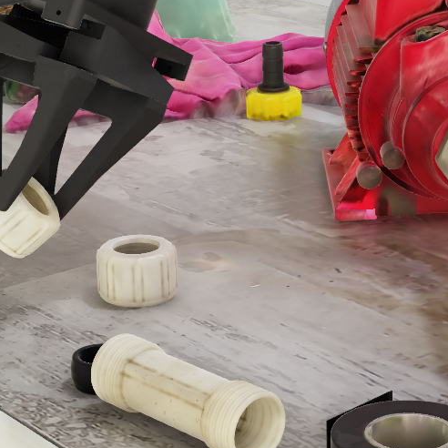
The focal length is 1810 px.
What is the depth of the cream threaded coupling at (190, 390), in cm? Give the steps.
Physical size: about 2.6 cm
Edge pixels: (175, 427), (200, 368)
Size in the image = sqrt((200 - 175)^2 + (427 - 368)^2) = 64 px
Distance from the camera = focal length * physical size / size in the image = 1810 * 2.6 / 64 = 73.5 cm
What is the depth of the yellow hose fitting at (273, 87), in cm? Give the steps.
Physical size: about 5.1 cm
Edge pixels: (273, 41), (273, 119)
Size in the image = 119 - 41 = 78 px
Distance from the camera = focal length * physical size / size in the image = 1810 * 5.1 / 78 = 118.3 cm
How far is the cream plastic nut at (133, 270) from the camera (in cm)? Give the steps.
Physical size: about 4.0 cm
Edge pixels: (96, 270), (177, 270)
Size in the image = 177 - 96 = 81 px
Distance from the camera = focal length * physical size / size in the image = 1810 * 4.0 / 81 = 89.4 cm
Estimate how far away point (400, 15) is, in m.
0.94
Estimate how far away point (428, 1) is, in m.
0.93
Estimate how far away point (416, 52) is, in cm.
88.2
